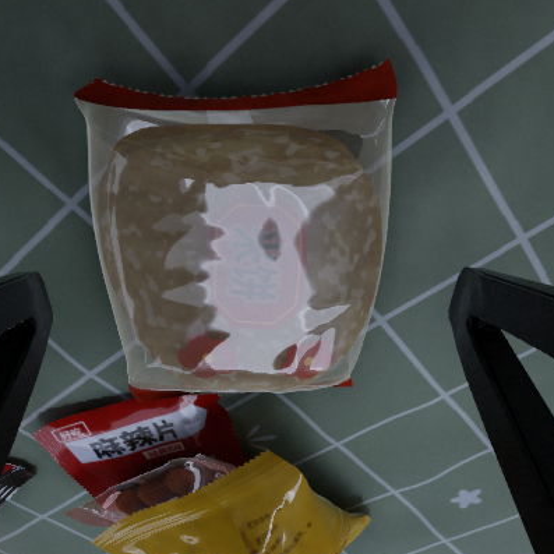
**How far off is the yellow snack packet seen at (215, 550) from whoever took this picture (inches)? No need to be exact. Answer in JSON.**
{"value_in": 6}

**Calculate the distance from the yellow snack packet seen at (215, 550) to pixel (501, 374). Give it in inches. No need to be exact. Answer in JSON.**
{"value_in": 5}

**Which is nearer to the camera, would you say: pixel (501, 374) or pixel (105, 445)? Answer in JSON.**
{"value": "pixel (501, 374)"}

